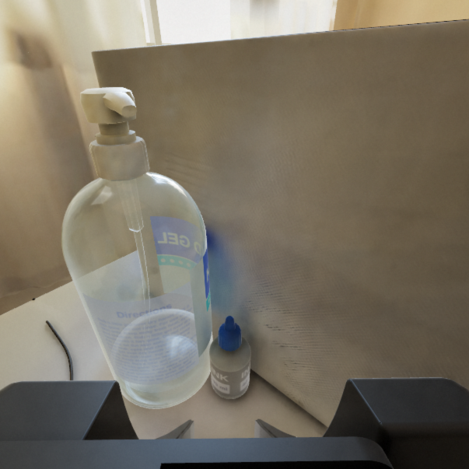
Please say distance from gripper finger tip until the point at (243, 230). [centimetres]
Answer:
11.7 cm
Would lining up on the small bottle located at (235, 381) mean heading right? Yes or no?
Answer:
yes
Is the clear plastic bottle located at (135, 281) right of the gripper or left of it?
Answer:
left
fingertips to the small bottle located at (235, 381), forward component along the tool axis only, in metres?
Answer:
0.082 m
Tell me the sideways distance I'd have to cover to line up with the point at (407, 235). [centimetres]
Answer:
8.2 cm right
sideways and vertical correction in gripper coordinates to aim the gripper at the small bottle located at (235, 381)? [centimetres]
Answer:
1.1 cm right, 4.9 cm down
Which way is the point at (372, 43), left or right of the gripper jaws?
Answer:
right
